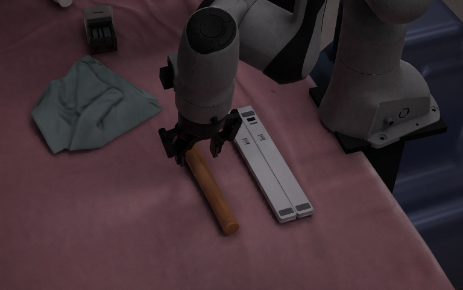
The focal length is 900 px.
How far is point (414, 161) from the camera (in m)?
2.034
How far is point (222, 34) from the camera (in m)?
1.218
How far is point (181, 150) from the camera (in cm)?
145.1
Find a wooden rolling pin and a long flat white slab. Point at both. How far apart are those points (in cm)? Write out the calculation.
Wooden rolling pin: at (203, 173), depth ≈ 150.4 cm
Long flat white slab: at (279, 179), depth ≈ 151.6 cm
Gap across the image ≈ 12.9 cm
Depth gap = 151.6 - 150.4 = 1.2 cm
Total distance = sqrt(gap across the image^2 + depth gap^2) = sqrt(12.9^2 + 1.2^2) = 13.0 cm
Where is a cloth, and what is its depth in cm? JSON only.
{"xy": [67, 105], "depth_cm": 160.6}
